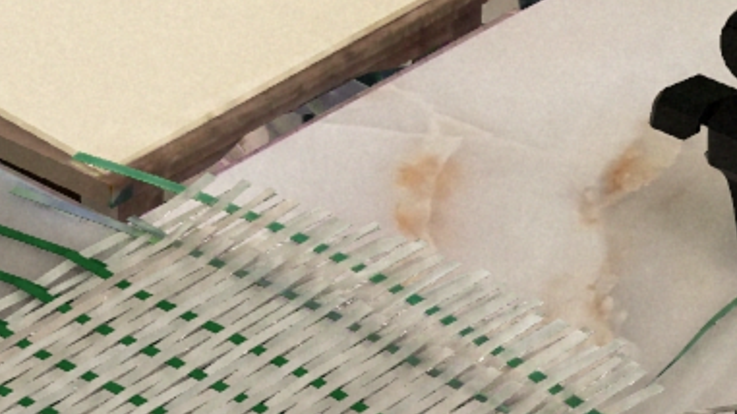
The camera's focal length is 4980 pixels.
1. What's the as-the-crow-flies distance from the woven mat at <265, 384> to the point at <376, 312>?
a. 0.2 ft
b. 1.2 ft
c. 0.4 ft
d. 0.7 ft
c. 0.4 ft
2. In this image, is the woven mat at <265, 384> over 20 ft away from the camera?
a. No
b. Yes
a. No
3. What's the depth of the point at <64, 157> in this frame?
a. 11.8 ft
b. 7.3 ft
a. 11.8 ft
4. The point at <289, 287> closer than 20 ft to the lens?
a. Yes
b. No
a. Yes
